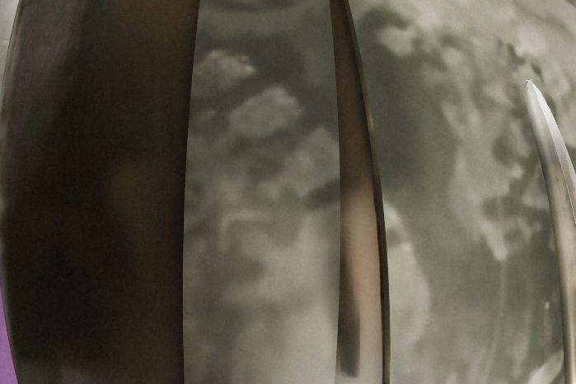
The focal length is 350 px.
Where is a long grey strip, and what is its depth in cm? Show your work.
Location: (252, 350)
Edges: (183, 247), (340, 247)
Size in the image = 340 − 183 = 157 px
Actual size ≈ 5.2 cm
Distance = focal length × actual size / size in the image = 350 × 5.2 / 157 = 11.6 cm
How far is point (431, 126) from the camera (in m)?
0.117
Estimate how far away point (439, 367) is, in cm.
11.1
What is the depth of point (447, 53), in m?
0.120
